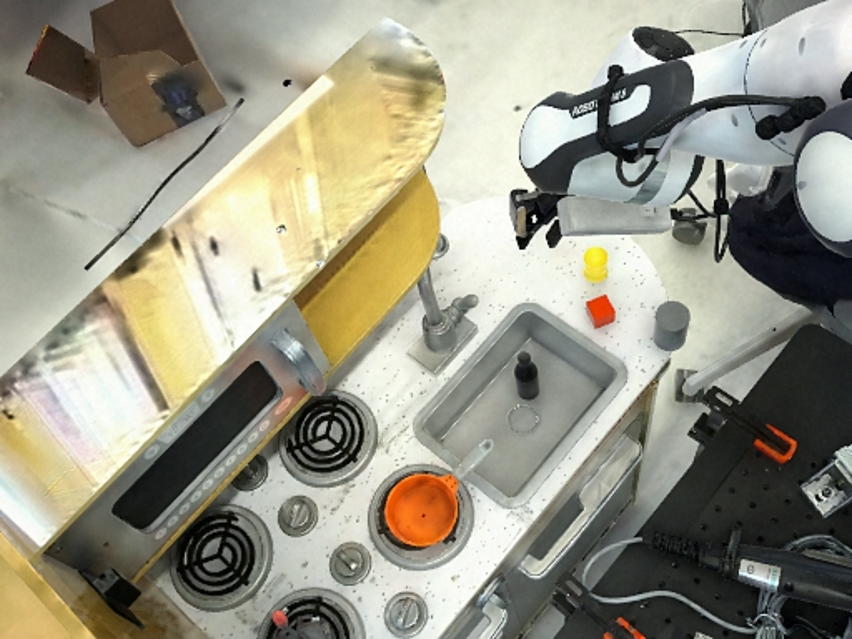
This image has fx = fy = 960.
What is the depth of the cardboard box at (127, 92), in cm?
228.9
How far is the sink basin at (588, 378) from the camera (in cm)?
128.5
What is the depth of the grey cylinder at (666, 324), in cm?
119.3
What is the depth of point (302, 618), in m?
1.146
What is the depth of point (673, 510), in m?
1.032
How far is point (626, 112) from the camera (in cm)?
81.5
